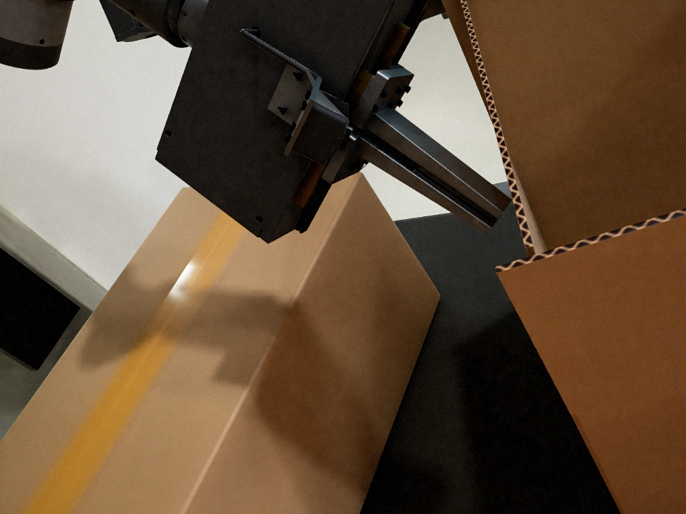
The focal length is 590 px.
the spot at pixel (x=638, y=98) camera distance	16.7 in
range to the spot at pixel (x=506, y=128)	17.6 in
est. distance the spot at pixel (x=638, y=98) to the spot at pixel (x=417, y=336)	11.4 in
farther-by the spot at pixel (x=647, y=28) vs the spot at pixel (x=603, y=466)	2.4 in
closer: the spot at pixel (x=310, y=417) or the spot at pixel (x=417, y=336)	The spot at pixel (x=310, y=417)
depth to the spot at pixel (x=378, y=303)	21.0 in
